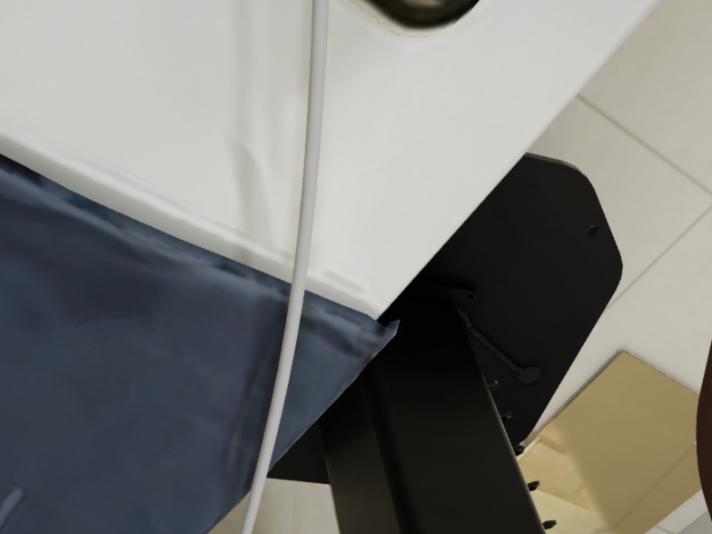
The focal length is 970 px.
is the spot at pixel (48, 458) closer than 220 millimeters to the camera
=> No
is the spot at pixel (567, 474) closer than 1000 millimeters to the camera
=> No
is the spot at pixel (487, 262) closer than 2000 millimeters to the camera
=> Yes
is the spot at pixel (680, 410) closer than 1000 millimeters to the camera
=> No
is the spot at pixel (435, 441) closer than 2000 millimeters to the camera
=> Yes
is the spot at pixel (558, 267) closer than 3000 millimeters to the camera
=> Yes
